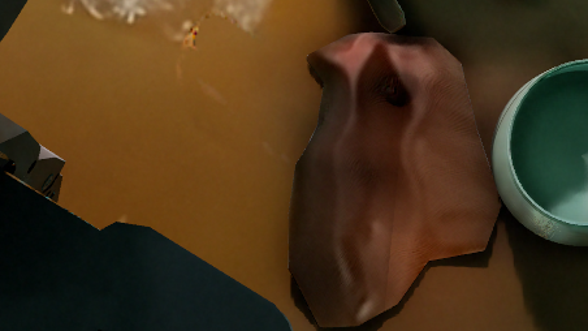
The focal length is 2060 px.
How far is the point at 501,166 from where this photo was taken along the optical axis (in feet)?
2.256

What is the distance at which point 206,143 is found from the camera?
2.350ft

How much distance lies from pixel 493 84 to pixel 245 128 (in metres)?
0.088

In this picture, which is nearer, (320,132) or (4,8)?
(4,8)

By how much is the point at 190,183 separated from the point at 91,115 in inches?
1.66

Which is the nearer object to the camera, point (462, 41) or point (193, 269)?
point (193, 269)

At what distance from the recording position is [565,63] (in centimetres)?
71.3

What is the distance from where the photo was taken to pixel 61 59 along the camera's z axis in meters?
0.722

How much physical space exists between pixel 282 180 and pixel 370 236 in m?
0.037

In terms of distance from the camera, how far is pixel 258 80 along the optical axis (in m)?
0.718

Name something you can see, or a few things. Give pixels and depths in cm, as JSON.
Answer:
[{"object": "pliers", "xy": [388, 3], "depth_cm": 70.9}, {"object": "reddish-brown cloth", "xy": [384, 170], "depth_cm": 70.6}]

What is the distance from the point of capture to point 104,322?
41.8cm

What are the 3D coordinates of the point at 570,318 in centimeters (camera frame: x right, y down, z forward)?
(9.4, 5.2, 70.3)

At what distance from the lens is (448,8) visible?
28.24 inches

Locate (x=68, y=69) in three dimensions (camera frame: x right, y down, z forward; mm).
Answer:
(-79, -34, 722)

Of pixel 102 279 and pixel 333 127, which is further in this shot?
pixel 333 127

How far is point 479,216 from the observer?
2.315 feet

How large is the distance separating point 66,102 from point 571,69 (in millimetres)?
175
